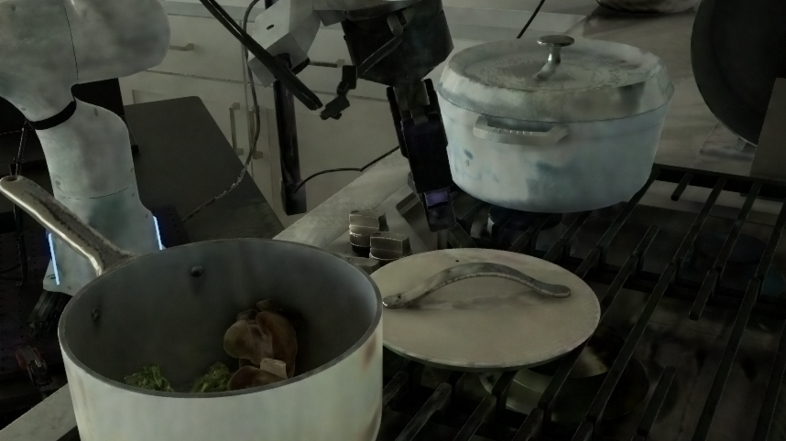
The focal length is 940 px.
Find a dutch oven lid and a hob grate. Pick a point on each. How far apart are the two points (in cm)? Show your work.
Dutch oven lid: at (474, 71), depth ≈ 101.5 cm
Hob grate: at (759, 439), depth ≈ 62.6 cm
Offset in the image plane ≈ 35.7 cm
Depth offset = 101.5 − 62.6 = 38.9 cm
Total distance = √(offset in the image plane² + depth offset²) = √(35.7² + 38.9²) = 52.8 cm
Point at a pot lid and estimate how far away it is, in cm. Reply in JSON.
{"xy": [529, 319], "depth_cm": 75.3}
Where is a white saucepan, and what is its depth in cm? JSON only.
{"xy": [190, 306], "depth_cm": 68.8}
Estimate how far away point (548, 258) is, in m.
0.88
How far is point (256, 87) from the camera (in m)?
2.51
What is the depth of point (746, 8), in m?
1.24
